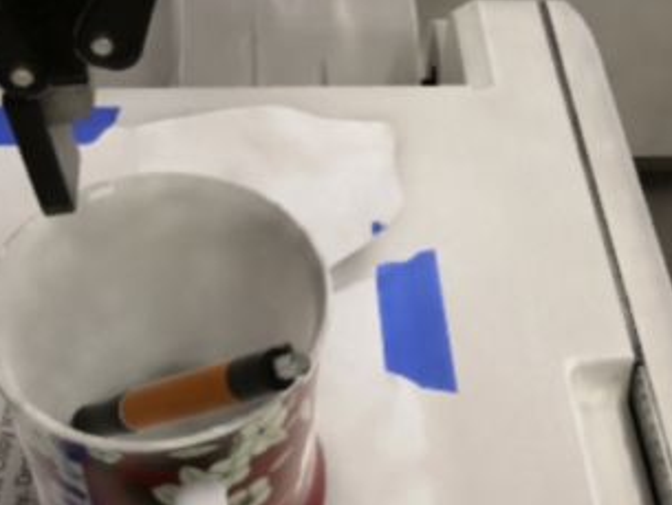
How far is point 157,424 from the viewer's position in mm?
322

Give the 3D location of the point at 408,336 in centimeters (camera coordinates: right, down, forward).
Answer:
(2.6, 3.0, 42.0)

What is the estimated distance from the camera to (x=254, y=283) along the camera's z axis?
1.171 ft

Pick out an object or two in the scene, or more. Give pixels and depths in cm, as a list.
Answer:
- pen [245,369]: 27.7 cm

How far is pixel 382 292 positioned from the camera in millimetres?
434

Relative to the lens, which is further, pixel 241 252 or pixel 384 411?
pixel 384 411

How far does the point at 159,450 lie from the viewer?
0.282 metres

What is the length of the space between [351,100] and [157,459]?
25.5 cm

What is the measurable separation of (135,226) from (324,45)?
0.991ft

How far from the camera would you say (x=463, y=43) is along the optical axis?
1.800ft

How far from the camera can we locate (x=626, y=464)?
0.407 metres

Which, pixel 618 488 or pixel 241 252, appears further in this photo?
pixel 618 488

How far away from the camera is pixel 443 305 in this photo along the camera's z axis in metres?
0.431

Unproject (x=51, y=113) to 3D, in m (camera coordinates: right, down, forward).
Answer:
(-0.063, -0.031, 0.265)

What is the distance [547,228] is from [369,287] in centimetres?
7.8

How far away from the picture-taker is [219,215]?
0.343 metres

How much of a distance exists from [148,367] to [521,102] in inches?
8.30

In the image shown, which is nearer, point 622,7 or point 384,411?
point 384,411
